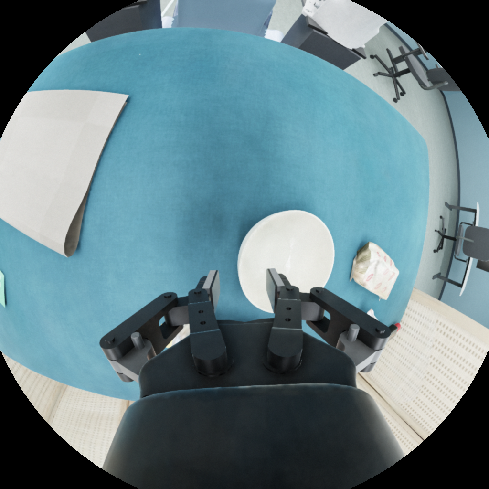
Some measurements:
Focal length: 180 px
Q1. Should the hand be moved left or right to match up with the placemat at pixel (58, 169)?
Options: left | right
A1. left

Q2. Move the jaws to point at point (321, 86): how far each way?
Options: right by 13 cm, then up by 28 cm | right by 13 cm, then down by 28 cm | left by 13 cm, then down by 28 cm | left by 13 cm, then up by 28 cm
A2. right by 13 cm, then up by 28 cm

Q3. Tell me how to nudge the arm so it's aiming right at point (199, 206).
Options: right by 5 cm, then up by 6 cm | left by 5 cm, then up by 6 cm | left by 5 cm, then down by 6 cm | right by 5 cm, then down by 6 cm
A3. left by 5 cm, then up by 6 cm

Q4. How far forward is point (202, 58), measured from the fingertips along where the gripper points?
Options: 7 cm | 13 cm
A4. 7 cm

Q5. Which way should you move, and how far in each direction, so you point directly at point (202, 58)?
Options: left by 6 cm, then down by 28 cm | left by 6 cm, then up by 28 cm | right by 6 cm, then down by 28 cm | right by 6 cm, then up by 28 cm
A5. left by 6 cm, then up by 28 cm

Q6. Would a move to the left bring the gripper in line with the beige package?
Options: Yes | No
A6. No

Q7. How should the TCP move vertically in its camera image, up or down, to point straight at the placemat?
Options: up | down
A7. up

